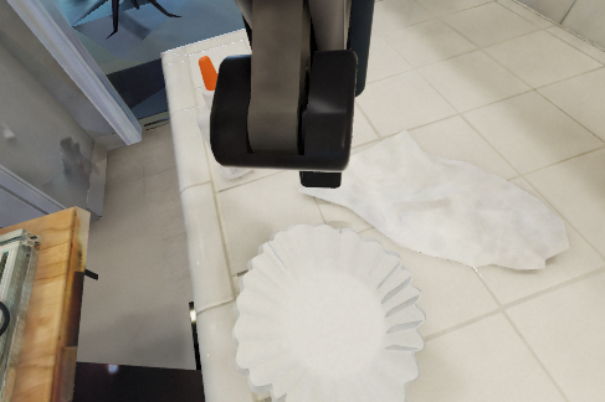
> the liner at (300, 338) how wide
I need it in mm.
Roughly 135 millimetres.
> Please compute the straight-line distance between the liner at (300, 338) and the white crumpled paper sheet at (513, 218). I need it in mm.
Roughly 236 millimetres.
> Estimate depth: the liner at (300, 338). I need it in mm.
Roughly 243 millimetres.
